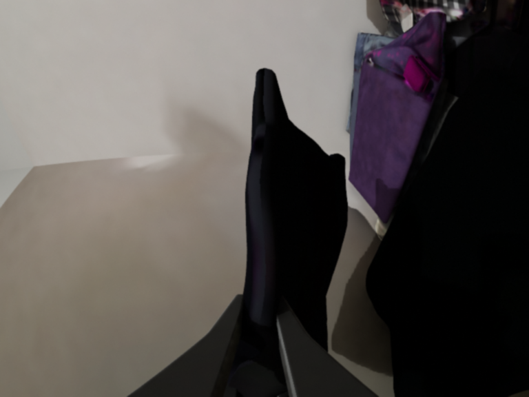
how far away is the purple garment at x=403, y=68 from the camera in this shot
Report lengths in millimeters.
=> about 294 mm
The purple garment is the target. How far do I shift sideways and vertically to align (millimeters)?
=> right: 182 mm / up: 123 mm
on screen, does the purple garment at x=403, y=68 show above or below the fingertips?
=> above
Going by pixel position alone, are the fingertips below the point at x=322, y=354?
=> no
